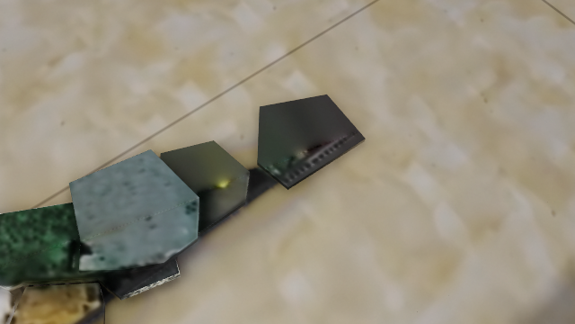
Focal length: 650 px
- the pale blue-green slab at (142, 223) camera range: 440 mm
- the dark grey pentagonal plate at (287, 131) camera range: 498 mm
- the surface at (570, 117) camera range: 531 mm
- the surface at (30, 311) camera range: 411 mm
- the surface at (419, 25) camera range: 572 mm
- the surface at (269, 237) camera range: 455 mm
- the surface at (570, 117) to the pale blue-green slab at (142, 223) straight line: 350 mm
